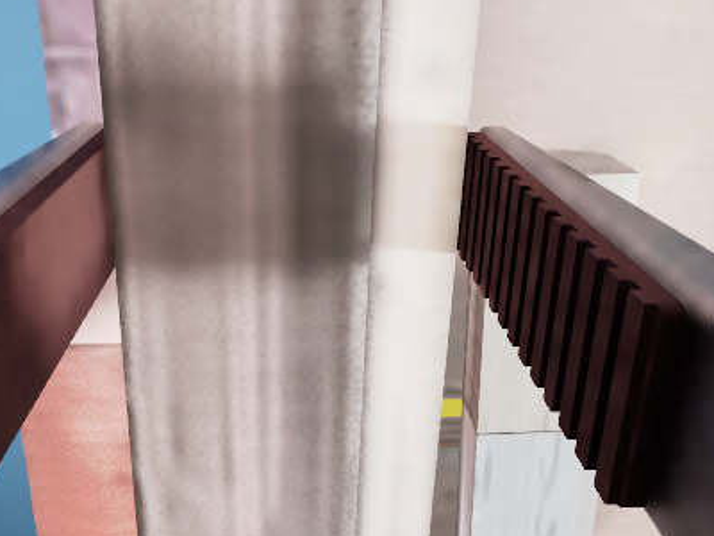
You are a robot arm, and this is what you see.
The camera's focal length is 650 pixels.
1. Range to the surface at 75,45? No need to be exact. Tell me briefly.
The surface at 75,45 sits about 18 centimeters away.
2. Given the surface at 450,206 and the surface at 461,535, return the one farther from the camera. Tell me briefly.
I think the surface at 461,535.
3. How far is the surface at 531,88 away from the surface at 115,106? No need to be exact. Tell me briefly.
Around 15 centimeters, point to point.
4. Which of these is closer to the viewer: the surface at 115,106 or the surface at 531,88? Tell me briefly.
Going with the surface at 115,106.
